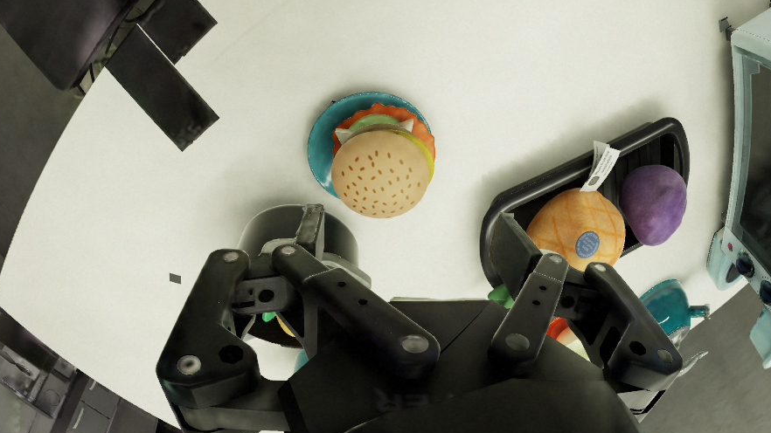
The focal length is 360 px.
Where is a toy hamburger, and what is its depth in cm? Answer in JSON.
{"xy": [389, 168], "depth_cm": 22.4}
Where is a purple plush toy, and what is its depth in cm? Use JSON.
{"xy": [649, 195], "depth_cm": 23.8}
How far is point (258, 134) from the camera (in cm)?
28.6
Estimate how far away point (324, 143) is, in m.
0.281
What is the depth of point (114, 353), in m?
0.506
